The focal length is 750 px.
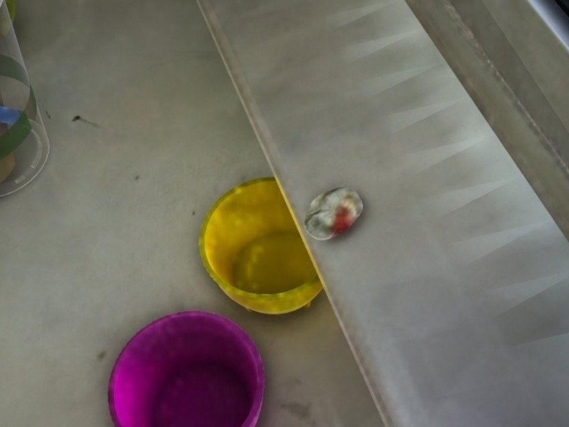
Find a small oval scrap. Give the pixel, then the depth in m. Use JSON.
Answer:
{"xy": [328, 211], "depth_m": 0.264}

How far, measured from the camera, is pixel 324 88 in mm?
300

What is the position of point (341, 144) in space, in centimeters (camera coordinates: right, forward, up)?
(2.2, 28.4, 2.6)

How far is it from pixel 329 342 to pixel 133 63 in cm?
20.1

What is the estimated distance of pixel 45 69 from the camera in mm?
424

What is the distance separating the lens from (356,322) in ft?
0.802

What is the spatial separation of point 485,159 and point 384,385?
95mm

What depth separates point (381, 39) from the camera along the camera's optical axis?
31.1cm

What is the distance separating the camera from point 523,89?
0.847ft

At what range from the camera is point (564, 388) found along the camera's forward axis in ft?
0.742

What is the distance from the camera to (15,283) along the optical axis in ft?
1.147

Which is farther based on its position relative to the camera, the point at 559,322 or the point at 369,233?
the point at 369,233

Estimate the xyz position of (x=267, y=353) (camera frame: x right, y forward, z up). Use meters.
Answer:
(-0.007, 0.319, -0.060)

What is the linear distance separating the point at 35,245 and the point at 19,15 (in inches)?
6.60

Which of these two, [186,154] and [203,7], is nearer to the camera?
[203,7]

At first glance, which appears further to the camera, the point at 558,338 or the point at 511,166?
the point at 511,166

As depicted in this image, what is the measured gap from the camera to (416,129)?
284 millimetres

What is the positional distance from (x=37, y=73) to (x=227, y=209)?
169 millimetres
